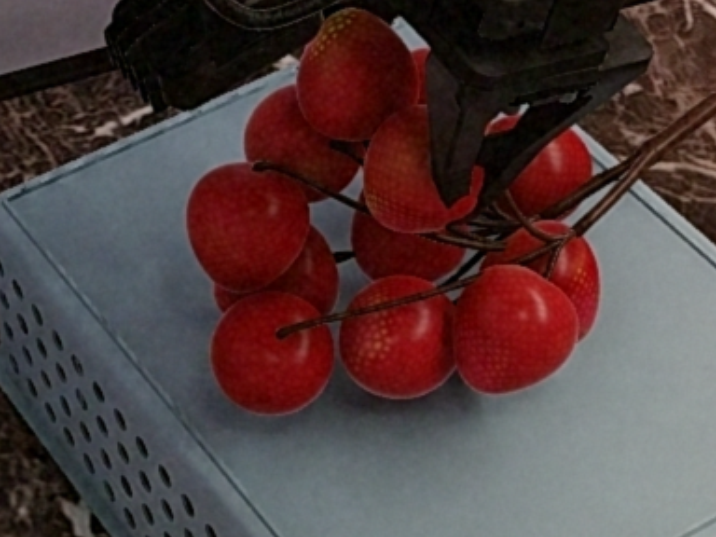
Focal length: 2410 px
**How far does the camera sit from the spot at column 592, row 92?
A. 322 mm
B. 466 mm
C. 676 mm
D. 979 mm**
C.

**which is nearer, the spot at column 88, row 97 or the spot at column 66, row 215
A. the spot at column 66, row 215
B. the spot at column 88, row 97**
A.

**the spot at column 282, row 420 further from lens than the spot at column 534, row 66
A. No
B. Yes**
B.

